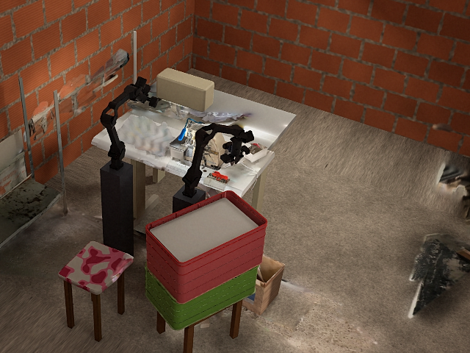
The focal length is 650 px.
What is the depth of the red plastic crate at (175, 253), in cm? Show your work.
Physical size ≈ 66.9 cm
Edge pixels: (151, 271), (261, 214)
Size in the image = √((261 - 151)² + (271 - 214)²) = 124 px
Distance = focal length × physical size / size in the image = 650 × 66.9 / 124 = 350.7 cm
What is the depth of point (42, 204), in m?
4.470
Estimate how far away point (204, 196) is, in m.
3.813
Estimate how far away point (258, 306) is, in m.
4.091
